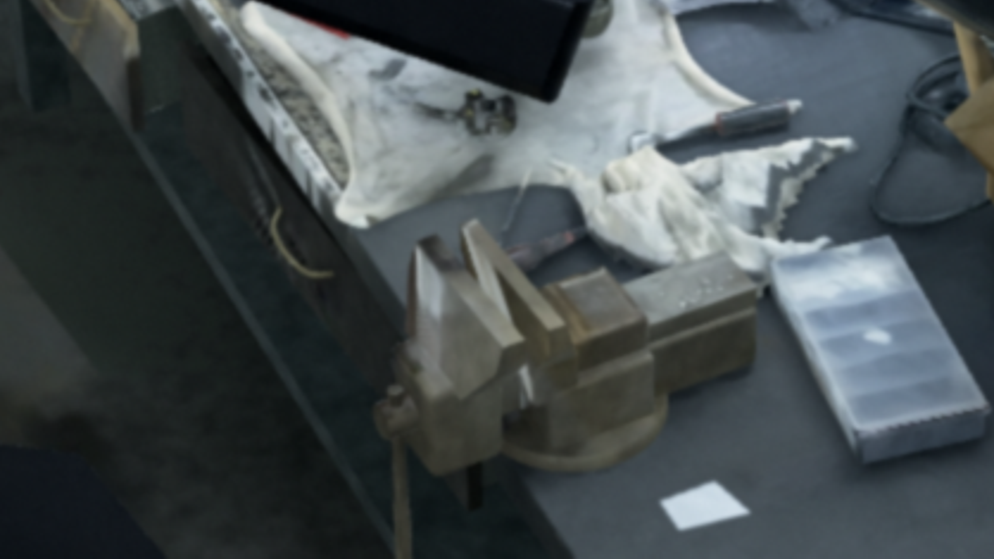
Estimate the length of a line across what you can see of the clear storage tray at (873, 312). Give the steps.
Physical size ≈ 10.8 cm
Edge pixels: (815, 380), (936, 318)
Size in the image = √((936 − 815)² + (380 − 318)²) = 136 px
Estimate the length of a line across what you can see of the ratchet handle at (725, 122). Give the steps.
Physical size ≈ 14.4 cm
Edge pixels: (625, 145), (788, 109)
Size in the image = √((788 − 625)² + (145 − 109)²) = 167 px
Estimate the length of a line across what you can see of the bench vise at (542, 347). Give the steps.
Physical size ≈ 19.6 cm
Edge pixels: (494, 240), (598, 468)
Size in the image = √((598 − 494)² + (468 − 240)²) = 251 px
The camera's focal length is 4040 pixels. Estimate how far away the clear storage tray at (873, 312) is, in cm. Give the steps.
Distance = focal length × physical size / size in the image = 4040 × 10.8 / 136 = 320.8 cm
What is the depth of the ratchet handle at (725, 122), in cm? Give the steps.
Distance = focal length × physical size / size in the image = 4040 × 14.4 / 167 = 348.4 cm
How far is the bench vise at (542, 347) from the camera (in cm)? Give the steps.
Distance = focal length × physical size / size in the image = 4040 × 19.6 / 251 = 315.5 cm
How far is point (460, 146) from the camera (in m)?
3.399
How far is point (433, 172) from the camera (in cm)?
337.3
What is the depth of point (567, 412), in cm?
308.0
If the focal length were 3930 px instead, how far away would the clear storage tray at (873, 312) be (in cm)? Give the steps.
Distance = focal length × physical size / size in the image = 3930 × 10.8 / 136 = 312.1 cm
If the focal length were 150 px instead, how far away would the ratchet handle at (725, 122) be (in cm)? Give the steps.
Distance = focal length × physical size / size in the image = 150 × 14.4 / 167 = 12.9 cm
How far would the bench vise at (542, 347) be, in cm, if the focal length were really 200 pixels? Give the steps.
Distance = focal length × physical size / size in the image = 200 × 19.6 / 251 = 15.6 cm
